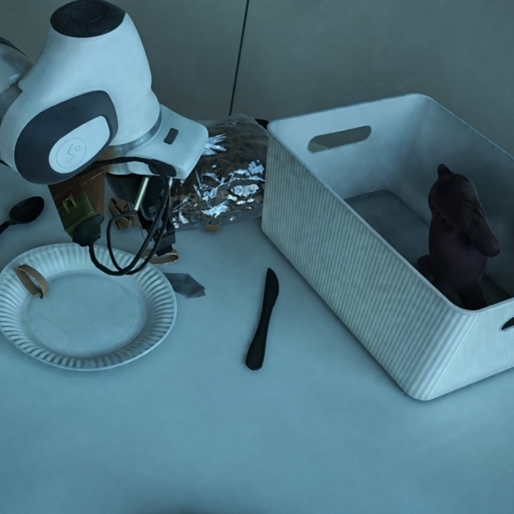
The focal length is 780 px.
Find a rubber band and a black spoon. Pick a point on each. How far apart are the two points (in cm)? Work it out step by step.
Rubber band: at (31, 271), depth: about 95.2 cm
Black spoon: at (36, 205), depth: about 108.9 cm
Gap in the image plane: about 9.5 cm
Depth gap = 108.9 - 95.2 = 13.7 cm
Total distance = sqrt(gap in the image plane^2 + depth gap^2) = sqrt(9.5^2 + 13.7^2) = 16.7 cm
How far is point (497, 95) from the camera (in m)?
1.307
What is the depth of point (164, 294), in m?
0.966
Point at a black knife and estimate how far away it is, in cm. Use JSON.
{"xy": [254, 351], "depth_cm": 93.2}
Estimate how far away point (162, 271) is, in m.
1.027
